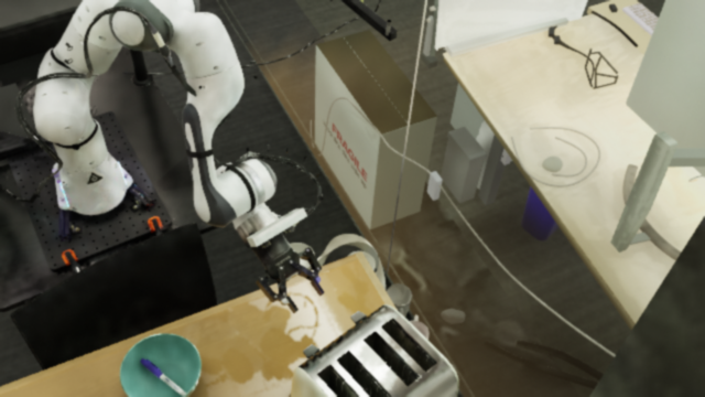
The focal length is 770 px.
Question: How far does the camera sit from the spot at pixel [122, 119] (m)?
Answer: ~2.17 m.

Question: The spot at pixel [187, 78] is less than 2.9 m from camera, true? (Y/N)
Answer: Y.

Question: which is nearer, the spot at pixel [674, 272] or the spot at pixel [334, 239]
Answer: The spot at pixel [674, 272].

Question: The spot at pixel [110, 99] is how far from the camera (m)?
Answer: ~2.22 m.

